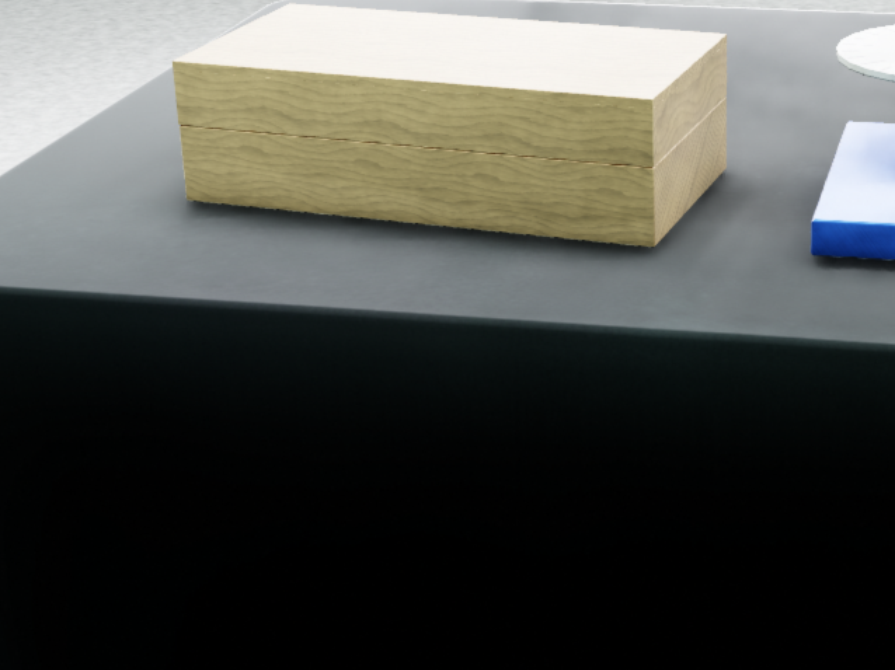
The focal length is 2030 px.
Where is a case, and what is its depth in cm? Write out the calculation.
Location: (588, 143)
Edge pixels: (176, 105), (726, 143)
Apparent span = √((726 - 176)² + (143 - 105)²) = 551 px
Physical span ≈ 28.3 cm
Depth = focal length × physical span / apparent span = 2030 × 28.3 / 551 = 104.3 cm
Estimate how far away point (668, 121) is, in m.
0.986
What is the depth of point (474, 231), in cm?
101.4
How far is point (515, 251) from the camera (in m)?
0.987
